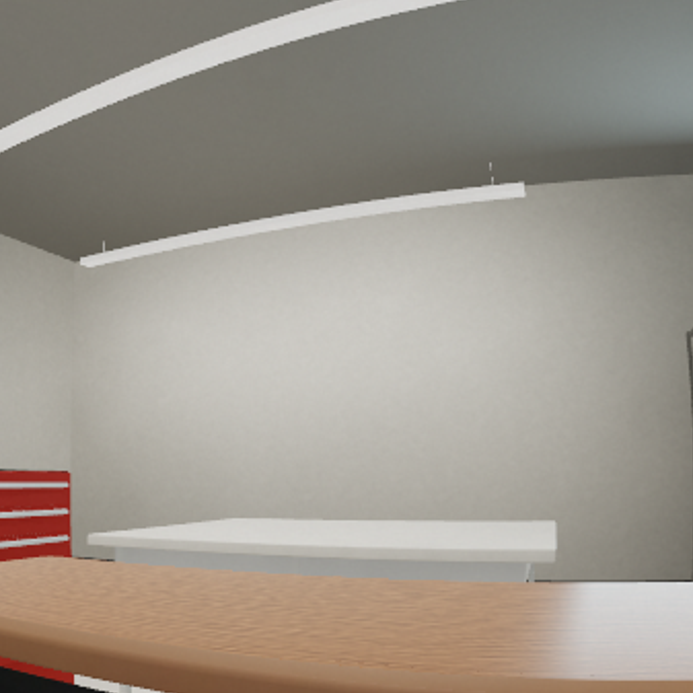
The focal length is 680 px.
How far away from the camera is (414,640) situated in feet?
1.003

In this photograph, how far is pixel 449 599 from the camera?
41.6 cm

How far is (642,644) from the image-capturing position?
278 mm

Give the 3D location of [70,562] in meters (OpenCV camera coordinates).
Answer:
(-0.253, 0.199, 0.567)

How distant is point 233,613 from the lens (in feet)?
1.199

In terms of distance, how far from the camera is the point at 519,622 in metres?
0.342

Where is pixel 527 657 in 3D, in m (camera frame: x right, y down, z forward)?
(0.084, 0.131, 0.270)

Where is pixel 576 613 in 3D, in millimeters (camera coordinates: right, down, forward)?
(138, 146, 356)

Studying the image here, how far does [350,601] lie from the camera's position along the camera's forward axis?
411mm

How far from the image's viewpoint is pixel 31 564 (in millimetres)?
540

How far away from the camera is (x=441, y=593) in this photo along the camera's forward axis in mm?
440

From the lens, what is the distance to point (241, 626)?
13.12 inches
